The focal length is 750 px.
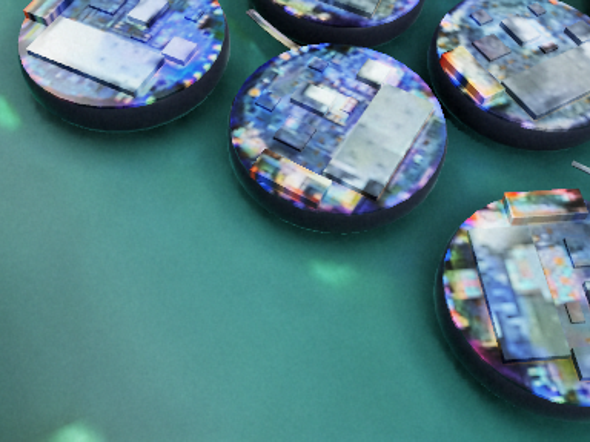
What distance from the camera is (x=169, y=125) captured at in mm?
163

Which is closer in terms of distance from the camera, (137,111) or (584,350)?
(584,350)

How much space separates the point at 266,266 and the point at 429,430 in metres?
0.043

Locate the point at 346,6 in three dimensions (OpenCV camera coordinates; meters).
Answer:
(0.012, -0.050, 0.174)

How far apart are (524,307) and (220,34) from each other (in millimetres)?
84

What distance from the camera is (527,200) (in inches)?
5.78

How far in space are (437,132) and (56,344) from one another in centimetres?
8.5

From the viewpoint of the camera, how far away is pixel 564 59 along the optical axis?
0.172m

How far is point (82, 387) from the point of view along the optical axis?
129 mm

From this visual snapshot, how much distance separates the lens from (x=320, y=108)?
15.4 cm

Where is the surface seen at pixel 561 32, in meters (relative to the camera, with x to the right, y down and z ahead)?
(0.063, -0.045, 0.179)

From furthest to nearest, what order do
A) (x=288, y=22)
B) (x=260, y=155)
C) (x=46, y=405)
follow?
(x=288, y=22) > (x=260, y=155) > (x=46, y=405)

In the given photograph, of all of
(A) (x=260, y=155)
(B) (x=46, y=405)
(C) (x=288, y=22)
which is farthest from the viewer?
(C) (x=288, y=22)

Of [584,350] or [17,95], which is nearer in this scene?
[584,350]

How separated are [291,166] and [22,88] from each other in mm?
65

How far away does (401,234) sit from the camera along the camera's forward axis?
15.4cm

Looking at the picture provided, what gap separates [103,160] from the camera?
0.511ft

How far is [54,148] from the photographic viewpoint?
156 mm

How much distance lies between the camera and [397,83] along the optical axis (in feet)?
0.527

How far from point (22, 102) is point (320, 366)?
0.087m

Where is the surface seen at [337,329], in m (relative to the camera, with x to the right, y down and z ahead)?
(0.008, 0.020, 0.140)

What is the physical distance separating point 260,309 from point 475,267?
4.1 centimetres

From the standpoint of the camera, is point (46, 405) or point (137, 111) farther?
point (137, 111)
